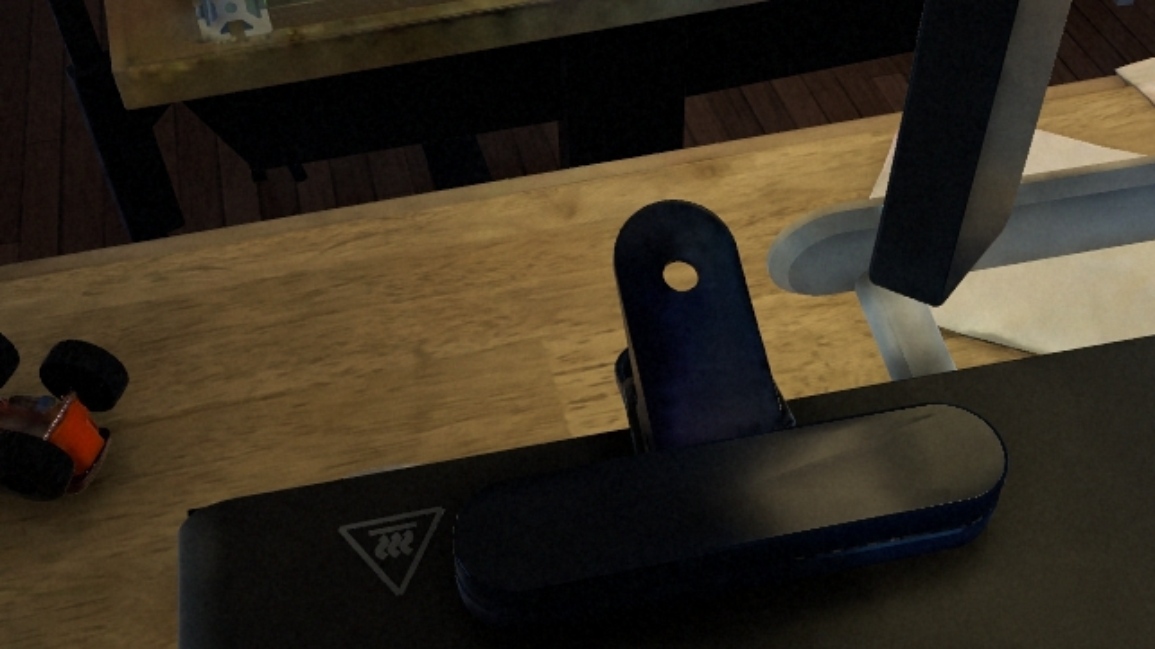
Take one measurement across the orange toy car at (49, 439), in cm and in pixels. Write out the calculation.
Actual size ≈ 5.7 cm
Endpoints: (30, 501), (80, 339)
Size in the image = √((80 − 30)² + (501 − 339)²) = 170 px
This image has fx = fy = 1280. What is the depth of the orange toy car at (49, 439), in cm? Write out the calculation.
Depth = focal length × actual size / size in the image = 1280 × 5.7 / 170 = 42.9 cm
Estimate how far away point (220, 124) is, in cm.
79.3
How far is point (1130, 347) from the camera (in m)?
0.231
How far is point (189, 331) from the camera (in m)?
0.512
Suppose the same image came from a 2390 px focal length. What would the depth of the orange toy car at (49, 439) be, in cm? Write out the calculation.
Depth = focal length × actual size / size in the image = 2390 × 5.7 / 170 = 80.1 cm
